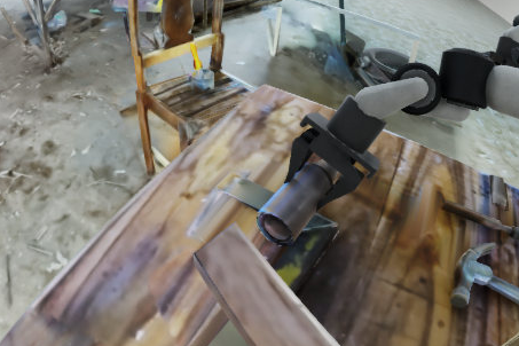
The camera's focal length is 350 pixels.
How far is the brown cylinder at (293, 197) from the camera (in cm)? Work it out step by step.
Real span ~ 5.1 cm
Opposite edges: (280, 187), (314, 214)
Apparent span = sqrt((314 - 280)**2 + (214 - 187)**2) = 43 px
Depth = focal length * real span / apparent span = 350 * 5.1 / 43 = 41.5 cm
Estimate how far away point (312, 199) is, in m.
0.41
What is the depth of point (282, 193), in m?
0.41
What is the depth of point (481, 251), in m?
0.47
